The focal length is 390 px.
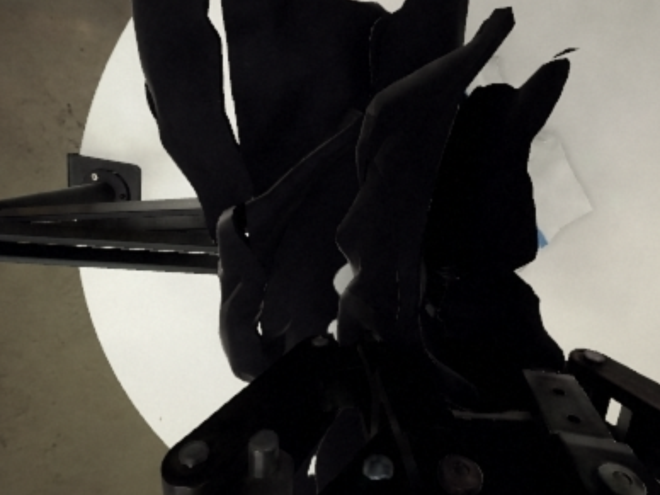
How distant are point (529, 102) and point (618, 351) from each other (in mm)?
522

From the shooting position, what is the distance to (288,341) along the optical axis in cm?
19.7

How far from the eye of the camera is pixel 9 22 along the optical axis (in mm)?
1068

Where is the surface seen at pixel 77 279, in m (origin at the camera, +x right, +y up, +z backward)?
(-0.817, -0.104, -1.276)

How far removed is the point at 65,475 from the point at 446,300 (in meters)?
1.920

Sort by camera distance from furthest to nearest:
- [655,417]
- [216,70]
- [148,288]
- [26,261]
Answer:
[148,288] > [26,261] > [216,70] > [655,417]

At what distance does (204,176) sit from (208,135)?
0.025m

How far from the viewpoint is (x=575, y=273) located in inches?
18.02

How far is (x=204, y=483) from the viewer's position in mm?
69

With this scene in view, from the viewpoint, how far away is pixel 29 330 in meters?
1.338

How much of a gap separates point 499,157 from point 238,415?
0.101 meters

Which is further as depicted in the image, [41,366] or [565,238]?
[41,366]

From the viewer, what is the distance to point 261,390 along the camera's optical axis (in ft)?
0.304

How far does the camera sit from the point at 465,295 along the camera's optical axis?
0.401 ft

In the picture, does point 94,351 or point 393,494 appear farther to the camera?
point 94,351

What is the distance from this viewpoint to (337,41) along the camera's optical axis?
14.7 cm

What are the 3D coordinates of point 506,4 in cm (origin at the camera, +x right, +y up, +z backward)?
(18.1, 25.0, -38.4)
